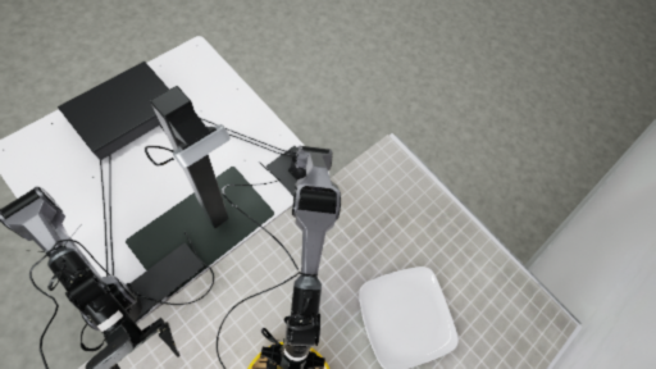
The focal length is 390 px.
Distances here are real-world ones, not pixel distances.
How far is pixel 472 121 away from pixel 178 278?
1.874 m

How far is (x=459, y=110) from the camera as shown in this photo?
7.566ft

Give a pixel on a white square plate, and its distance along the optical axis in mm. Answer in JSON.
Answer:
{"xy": [408, 296], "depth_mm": 1082}

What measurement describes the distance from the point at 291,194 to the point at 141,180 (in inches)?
16.92

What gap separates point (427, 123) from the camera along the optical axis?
2.240 metres

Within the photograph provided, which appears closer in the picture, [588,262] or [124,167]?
[124,167]

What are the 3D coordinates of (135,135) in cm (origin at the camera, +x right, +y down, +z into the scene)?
(-56.4, -14.4, 114.4)

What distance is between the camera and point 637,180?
1.830 m

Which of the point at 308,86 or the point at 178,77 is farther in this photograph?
the point at 308,86

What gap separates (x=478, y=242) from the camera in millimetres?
1181

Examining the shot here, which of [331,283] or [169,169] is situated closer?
[331,283]

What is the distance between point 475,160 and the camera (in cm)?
218.7

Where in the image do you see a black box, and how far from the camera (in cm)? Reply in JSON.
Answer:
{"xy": [130, 92], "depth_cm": 116.2}

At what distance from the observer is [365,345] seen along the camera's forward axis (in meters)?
1.025

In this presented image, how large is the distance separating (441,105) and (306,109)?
31.41 inches

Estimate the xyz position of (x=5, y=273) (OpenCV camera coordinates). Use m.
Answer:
(-1.360, 0.376, 1.651)

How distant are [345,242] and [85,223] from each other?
0.710 meters

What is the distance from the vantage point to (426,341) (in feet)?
3.421

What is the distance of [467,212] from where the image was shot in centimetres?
121.7
